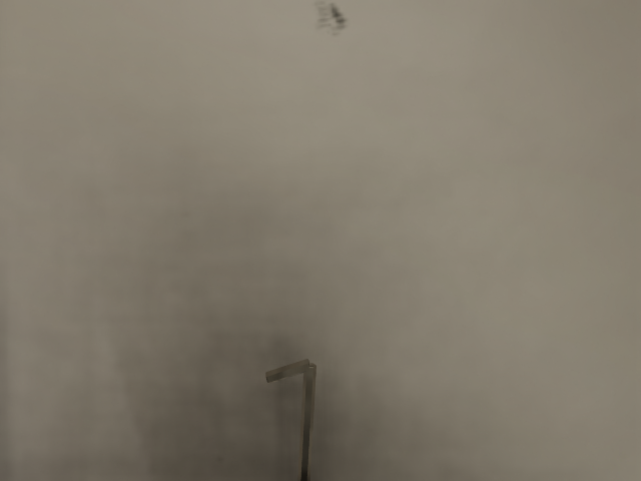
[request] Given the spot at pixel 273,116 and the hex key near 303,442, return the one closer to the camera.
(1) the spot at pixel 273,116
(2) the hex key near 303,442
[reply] (2)
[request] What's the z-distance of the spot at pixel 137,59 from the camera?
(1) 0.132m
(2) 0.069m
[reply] (1)
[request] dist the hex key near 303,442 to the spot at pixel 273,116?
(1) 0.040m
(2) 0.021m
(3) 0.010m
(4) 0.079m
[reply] (4)
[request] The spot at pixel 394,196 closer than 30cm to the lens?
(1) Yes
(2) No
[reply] (1)
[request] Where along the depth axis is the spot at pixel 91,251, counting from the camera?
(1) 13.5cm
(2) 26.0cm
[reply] (1)
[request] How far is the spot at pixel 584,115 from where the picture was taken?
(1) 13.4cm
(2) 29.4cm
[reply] (1)
